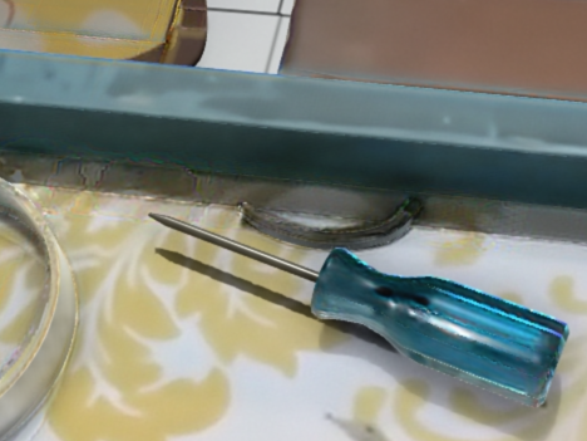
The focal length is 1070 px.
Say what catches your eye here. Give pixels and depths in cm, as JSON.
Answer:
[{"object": "blue handled screwdriver", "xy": [450, 346], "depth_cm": 24.5}]

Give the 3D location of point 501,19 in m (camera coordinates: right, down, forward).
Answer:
(0.058, -0.056, 0.300)

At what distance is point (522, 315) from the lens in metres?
0.246

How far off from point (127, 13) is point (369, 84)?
0.714 metres

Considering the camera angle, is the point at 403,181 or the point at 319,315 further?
the point at 403,181

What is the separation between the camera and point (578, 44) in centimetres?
29.3

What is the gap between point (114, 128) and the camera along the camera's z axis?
11.30 inches

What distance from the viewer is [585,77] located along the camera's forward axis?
287mm

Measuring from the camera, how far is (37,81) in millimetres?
288

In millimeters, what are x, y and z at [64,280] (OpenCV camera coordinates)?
(-57, 15, 268)

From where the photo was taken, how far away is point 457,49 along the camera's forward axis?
0.969 feet

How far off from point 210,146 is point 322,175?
0.031 m

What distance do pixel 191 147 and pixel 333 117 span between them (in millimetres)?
41

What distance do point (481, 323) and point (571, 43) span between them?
0.308ft

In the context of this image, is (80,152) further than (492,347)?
Yes

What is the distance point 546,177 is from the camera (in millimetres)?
273

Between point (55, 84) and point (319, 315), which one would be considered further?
point (55, 84)

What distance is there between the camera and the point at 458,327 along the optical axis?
24.5 centimetres
